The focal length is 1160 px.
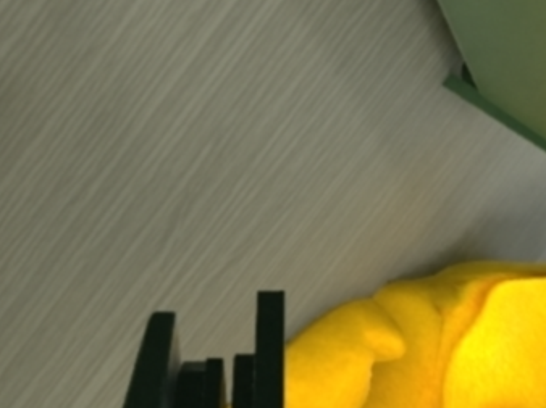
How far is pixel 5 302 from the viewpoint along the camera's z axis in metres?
0.216

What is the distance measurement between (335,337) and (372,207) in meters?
0.040

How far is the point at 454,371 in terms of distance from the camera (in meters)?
0.354

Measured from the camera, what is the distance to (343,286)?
0.338 meters

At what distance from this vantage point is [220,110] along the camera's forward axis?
0.234 m

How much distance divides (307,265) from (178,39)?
0.113 m

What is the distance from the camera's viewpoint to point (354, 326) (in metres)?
0.338

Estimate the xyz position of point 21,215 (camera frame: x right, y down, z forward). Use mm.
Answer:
(-44, 2, 205)

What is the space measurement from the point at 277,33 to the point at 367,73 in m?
0.045

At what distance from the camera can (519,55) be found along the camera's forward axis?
249 mm

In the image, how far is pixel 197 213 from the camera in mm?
251

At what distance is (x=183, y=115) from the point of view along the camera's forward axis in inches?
8.86

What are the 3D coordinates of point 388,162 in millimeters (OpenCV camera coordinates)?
(31, -11, 311)

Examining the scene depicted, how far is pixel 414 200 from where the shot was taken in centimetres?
34.1

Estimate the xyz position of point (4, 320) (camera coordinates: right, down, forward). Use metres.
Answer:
(-0.051, 0.022, 0.219)

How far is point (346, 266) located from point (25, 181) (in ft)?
0.484

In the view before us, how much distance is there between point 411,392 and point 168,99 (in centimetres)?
16.0
